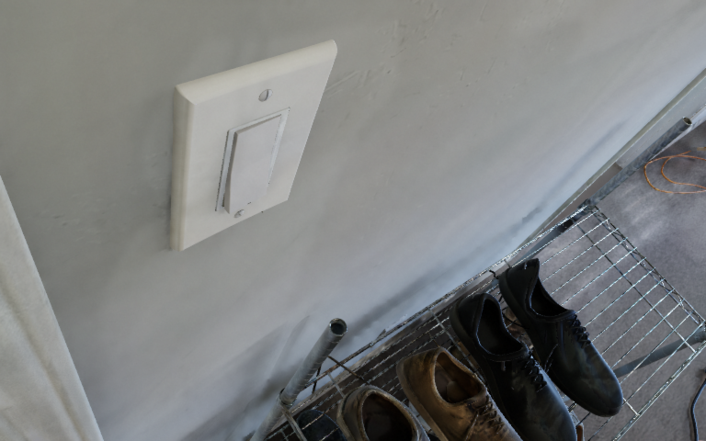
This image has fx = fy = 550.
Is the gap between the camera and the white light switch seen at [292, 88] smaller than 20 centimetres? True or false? false
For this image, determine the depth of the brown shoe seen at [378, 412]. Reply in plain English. It's roughly 87.3 centimetres from the lens.
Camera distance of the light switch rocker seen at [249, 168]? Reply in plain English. About 28.0 centimetres from the camera.
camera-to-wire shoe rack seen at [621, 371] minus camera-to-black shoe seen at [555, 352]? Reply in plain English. That's about 43.2 centimetres.
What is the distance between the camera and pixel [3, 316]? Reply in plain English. Roughly 23.5 centimetres from the viewpoint.
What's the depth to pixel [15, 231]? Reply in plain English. 19.6 centimetres or so.
